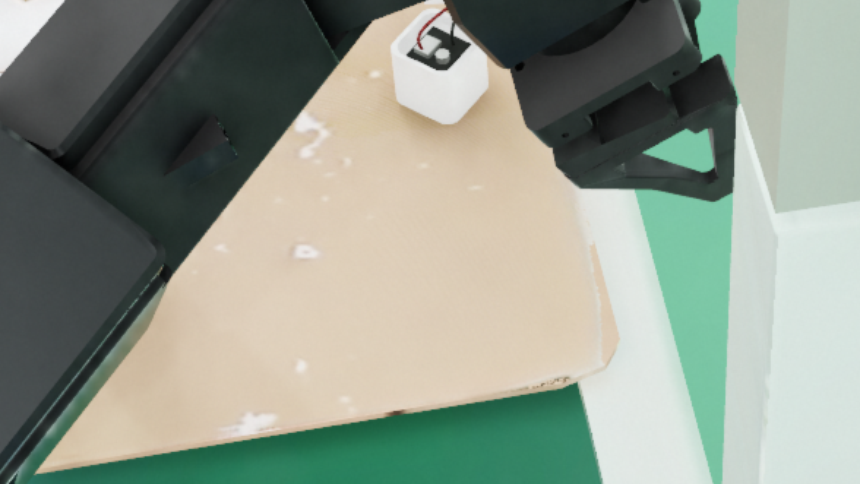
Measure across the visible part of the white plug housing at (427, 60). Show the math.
Real span ≈ 4.3 cm
Opposite edges: (400, 35), (473, 102)
Span in pixels = √((473 - 400)² + (102 - 35)²) = 99 px
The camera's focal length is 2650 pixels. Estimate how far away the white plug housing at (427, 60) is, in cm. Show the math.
Depth = focal length × real span / span in pixels = 2650 × 4.3 / 99 = 115.1 cm
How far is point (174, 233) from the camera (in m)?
0.844
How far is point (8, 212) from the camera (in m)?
0.775
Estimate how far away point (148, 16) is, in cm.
82.6
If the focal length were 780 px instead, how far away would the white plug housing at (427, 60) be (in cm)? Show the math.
Depth = focal length × real span / span in pixels = 780 × 4.3 / 99 = 33.9 cm
